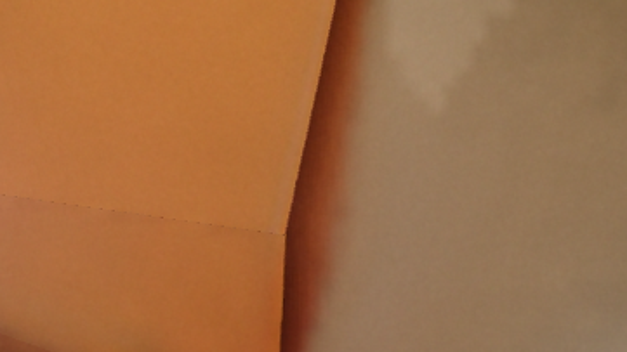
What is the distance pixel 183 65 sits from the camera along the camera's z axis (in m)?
0.219

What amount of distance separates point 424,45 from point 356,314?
0.265 ft

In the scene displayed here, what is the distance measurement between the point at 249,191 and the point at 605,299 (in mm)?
95

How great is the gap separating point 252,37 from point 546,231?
4.20 inches

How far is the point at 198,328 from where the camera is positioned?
0.640 feet

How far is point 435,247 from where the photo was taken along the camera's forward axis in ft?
0.578

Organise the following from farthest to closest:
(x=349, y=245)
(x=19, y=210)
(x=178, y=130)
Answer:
(x=19, y=210) → (x=178, y=130) → (x=349, y=245)

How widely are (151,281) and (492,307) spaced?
104 millimetres

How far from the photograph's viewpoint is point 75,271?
222mm

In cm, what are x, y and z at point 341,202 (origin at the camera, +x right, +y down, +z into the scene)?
(0.8, 0.8, 19.2)

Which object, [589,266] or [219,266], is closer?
[589,266]

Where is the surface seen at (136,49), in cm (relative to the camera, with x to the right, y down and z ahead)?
(-6.7, -4.8, 23.3)

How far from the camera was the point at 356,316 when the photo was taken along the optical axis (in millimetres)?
181

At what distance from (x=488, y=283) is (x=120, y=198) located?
120 mm

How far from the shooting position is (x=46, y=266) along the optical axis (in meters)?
0.230

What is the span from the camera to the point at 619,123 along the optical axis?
163 mm

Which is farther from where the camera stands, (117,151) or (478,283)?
(117,151)

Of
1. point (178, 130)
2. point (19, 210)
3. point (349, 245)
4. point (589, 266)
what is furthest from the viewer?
point (19, 210)

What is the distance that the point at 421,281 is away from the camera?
176 millimetres

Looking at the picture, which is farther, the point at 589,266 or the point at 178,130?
the point at 178,130

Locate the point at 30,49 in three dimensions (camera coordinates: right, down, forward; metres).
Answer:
(-0.125, -0.056, 0.266)

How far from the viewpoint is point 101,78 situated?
237 mm

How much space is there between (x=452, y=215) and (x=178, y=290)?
87 millimetres
